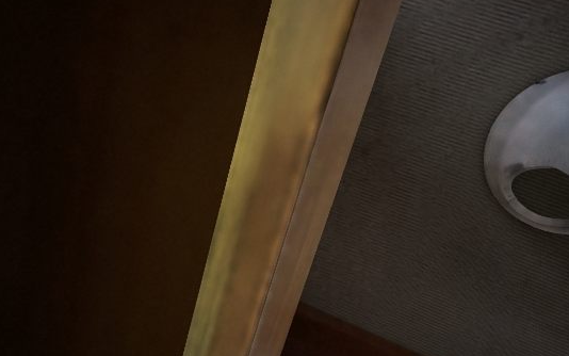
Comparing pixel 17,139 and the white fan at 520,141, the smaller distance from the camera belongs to pixel 17,139.
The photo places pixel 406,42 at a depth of 0.765 metres.
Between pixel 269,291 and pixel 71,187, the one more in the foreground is pixel 269,291.
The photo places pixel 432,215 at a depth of 0.823 metres.
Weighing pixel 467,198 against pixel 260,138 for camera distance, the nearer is pixel 260,138.
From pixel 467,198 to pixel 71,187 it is 0.656 metres.
